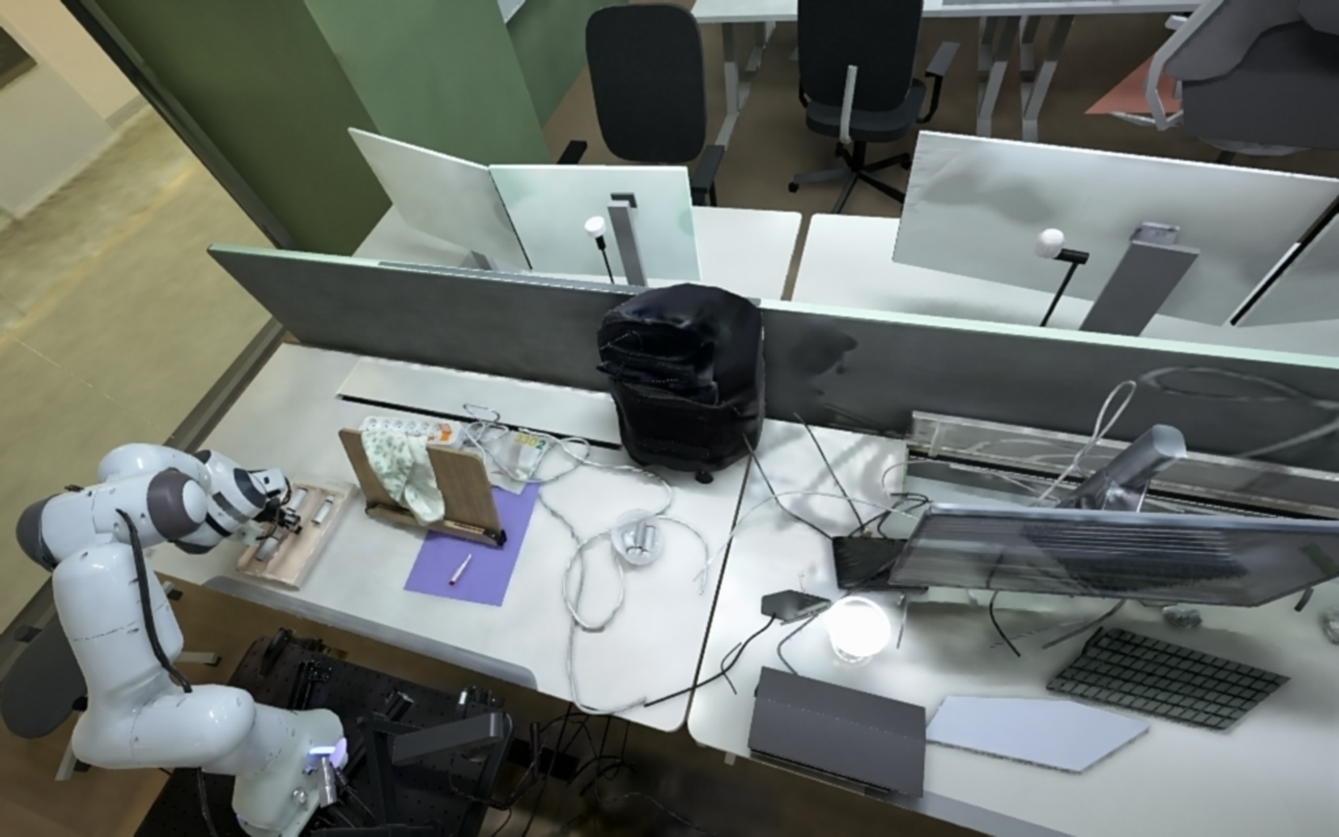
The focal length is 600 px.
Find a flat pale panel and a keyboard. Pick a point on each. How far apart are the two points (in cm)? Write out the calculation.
Flat pale panel: at (1046, 736), depth ≈ 106.9 cm
Keyboard: at (1114, 666), depth ≈ 111.2 cm
Gap in the image plane ≈ 18.9 cm
Depth gap = 111.2 - 106.9 = 4.3 cm
Total distance = sqrt(gap in the image plane^2 + depth gap^2) = sqrt(18.9^2 + 4.3^2) = 19.4 cm
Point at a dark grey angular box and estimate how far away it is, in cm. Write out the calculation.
Location: (830, 713)
Edge pixels: (753, 709), (925, 753)
Span in pixels = sqrt((925 - 753)^2 + (753 - 709)^2) = 178 px
True span ≈ 30.6 cm
Depth = focal length * true span / span in pixels = 600 * 30.6 / 178 = 103.1 cm
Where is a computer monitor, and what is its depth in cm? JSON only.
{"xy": [1224, 563], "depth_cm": 90.1}
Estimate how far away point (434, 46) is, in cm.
239.4
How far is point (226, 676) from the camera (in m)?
2.128
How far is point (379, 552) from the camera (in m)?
1.493
